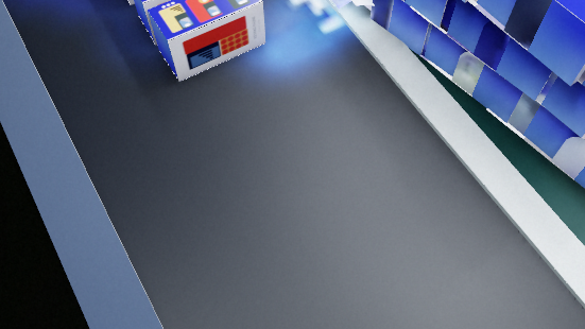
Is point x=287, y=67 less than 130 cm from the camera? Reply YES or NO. YES.
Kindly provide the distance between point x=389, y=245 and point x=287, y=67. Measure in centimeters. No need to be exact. Roughly 27 cm.
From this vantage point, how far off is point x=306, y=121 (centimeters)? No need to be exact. Roughly 73 cm.
